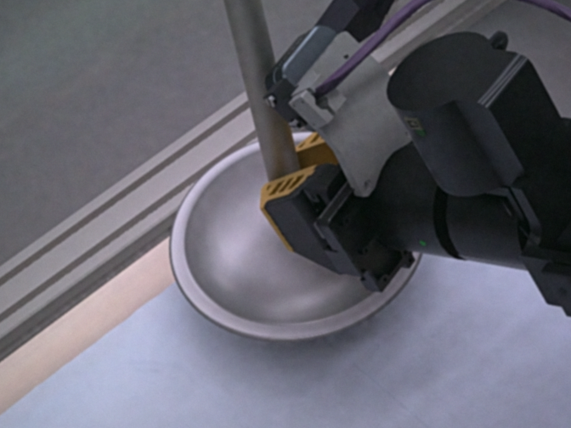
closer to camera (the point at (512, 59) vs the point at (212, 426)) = the point at (512, 59)
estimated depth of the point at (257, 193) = 1.34 m
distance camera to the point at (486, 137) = 1.10 m
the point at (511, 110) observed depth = 1.09 m
